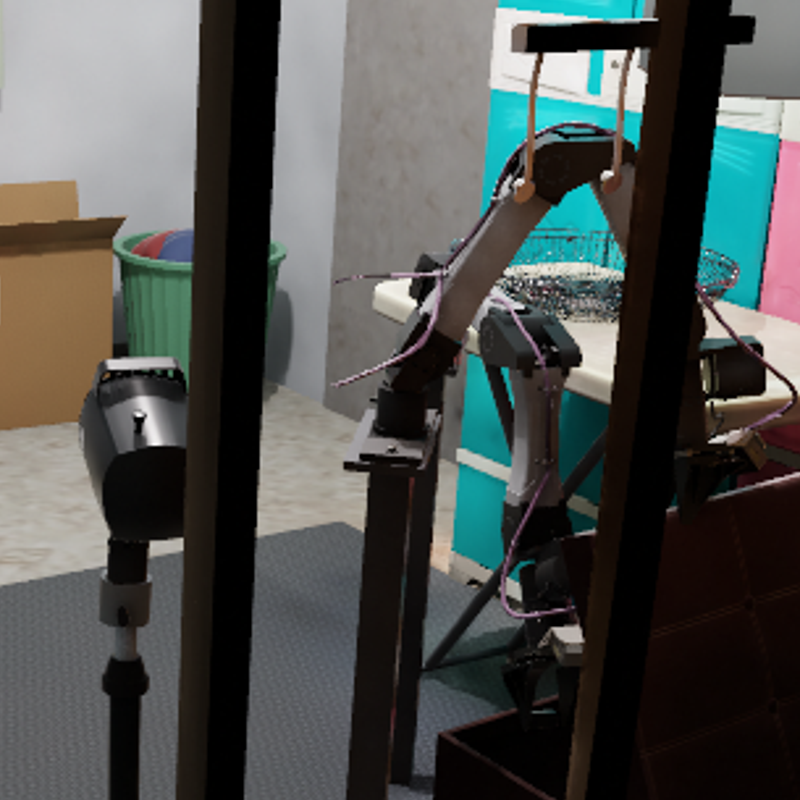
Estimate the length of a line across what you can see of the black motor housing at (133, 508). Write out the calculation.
Actual span ≈ 29.1 cm
Edges: (133, 356), (133, 626)
Apparent span = 626 - 356 = 270 px
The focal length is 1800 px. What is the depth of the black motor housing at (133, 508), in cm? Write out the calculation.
Depth = focal length * actual span / apparent span = 1800 * 29.1 / 270 = 194.0 cm
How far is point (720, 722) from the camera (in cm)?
213.7
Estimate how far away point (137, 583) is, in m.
1.926
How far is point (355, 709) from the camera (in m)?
2.359
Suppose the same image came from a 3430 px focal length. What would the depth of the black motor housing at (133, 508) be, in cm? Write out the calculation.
Depth = focal length * actual span / apparent span = 3430 * 29.1 / 270 = 369.7 cm
